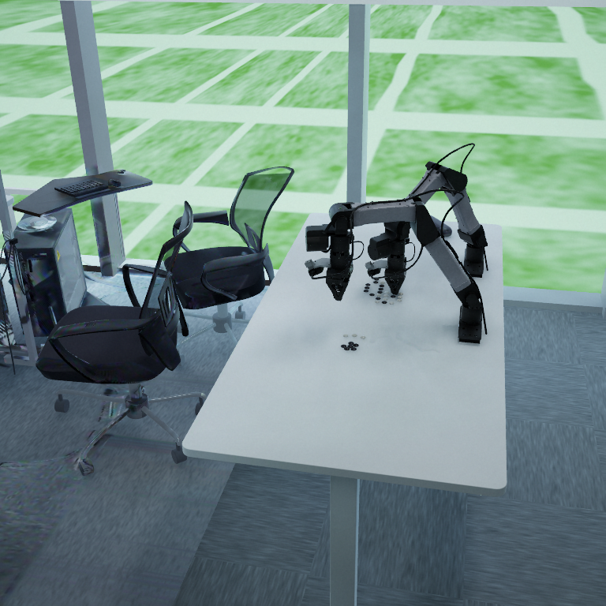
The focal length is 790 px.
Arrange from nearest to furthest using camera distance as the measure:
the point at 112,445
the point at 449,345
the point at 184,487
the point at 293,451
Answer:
1. the point at 293,451
2. the point at 449,345
3. the point at 184,487
4. the point at 112,445

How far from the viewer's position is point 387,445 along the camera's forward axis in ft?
6.483

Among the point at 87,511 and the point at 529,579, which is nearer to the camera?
the point at 529,579

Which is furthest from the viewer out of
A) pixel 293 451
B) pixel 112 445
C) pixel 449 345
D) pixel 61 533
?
pixel 112 445

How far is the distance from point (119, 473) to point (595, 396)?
2.057 metres

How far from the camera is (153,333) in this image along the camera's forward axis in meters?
2.833

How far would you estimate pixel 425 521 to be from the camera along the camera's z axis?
281.5 cm

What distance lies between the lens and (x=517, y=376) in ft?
11.881

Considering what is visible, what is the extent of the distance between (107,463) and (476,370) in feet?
5.216

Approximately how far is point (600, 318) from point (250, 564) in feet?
7.802

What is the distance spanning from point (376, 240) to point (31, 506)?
5.261 ft

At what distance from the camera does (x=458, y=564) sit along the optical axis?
8.645 feet

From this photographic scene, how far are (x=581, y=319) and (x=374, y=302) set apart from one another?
73.96 inches

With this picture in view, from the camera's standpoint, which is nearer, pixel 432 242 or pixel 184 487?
pixel 432 242

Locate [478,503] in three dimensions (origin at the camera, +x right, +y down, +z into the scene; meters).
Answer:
(0.643, 0.735, 2.890)

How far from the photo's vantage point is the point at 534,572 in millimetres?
2601

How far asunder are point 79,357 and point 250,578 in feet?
3.364

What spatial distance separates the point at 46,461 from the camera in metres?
3.133

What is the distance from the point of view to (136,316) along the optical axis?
10.536 feet

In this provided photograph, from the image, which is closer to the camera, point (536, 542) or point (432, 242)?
point (432, 242)

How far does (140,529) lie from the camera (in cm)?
279.6

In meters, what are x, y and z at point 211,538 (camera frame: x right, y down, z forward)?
(-0.321, 0.823, 2.756)

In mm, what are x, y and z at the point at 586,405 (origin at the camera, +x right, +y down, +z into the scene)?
(1227, 446, 3414)
